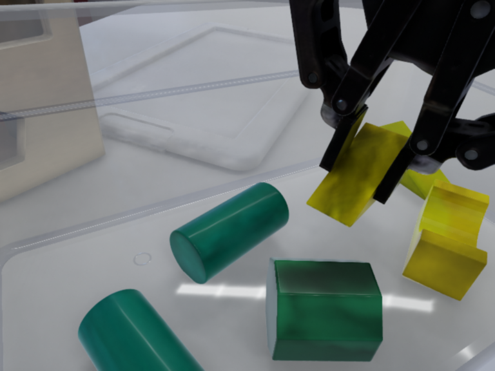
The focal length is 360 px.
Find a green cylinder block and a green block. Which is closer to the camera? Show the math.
Green cylinder block: pixel (206, 239), depth ≈ 16.5 cm
Green block: pixel (315, 321), depth ≈ 13.1 cm
Depths: 13.1 < 16.5
Closer: green block
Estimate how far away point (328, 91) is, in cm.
18.0
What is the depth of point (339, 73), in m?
0.17
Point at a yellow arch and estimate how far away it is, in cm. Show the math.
Position in the image: (439, 261)
Edges: (414, 229), (486, 252)
Span in pixels = √((486 − 414)² + (252 − 229)²) = 76 px
True span ≈ 4.0 cm
Distance from the camera = focal length × true span / span in pixels = 360 × 4.0 / 76 = 18.9 cm
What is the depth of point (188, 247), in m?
0.17
